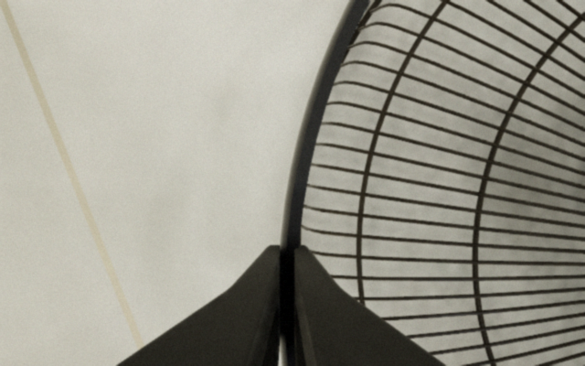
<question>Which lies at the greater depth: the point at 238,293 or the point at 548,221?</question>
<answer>The point at 548,221.</answer>
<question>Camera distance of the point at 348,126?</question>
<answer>5.9 inches.</answer>
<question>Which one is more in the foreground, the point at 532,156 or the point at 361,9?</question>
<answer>The point at 361,9.</answer>
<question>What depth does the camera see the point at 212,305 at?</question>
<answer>2.7 inches.</answer>
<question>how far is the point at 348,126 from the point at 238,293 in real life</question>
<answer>3.6 inches.</answer>
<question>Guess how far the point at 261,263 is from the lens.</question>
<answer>3.6 inches.</answer>
